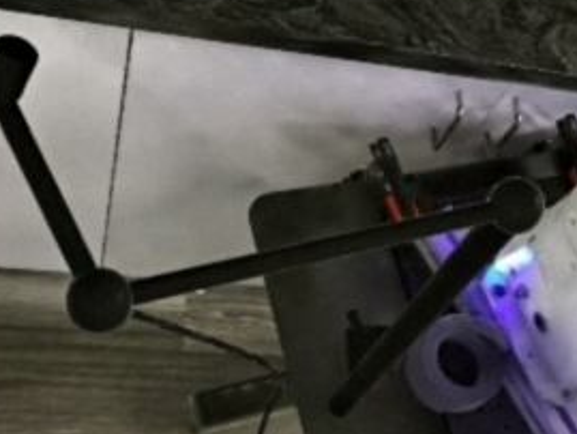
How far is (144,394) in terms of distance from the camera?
5.949 ft

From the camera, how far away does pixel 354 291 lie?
1.165 m

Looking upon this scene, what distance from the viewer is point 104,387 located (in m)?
1.805

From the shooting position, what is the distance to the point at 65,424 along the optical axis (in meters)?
1.768

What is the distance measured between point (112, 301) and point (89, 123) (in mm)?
804

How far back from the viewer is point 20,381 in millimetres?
1782

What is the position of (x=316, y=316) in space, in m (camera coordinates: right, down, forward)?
(0.032, 0.112, 1.143)

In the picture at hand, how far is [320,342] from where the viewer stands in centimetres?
113.1

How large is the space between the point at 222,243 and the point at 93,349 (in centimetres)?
30.6

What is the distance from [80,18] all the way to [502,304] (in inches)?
21.77

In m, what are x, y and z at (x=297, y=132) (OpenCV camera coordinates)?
(0.013, -0.114, 1.376)

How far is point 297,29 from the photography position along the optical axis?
114.0 cm

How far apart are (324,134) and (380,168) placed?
0.617 feet

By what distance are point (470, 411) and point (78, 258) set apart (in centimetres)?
63.2

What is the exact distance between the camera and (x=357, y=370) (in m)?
0.996

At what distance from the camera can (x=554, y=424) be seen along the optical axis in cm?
108.4

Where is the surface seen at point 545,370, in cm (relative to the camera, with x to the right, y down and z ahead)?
(27.9, 16.7, 108.0)
